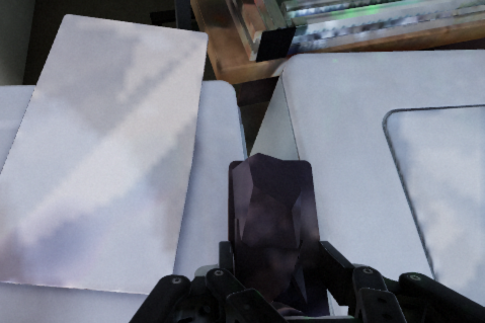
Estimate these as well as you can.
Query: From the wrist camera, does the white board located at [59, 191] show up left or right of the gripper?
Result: Left.
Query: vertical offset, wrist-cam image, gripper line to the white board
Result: 29 mm up.
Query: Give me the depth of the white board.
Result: Approximately 219 mm.
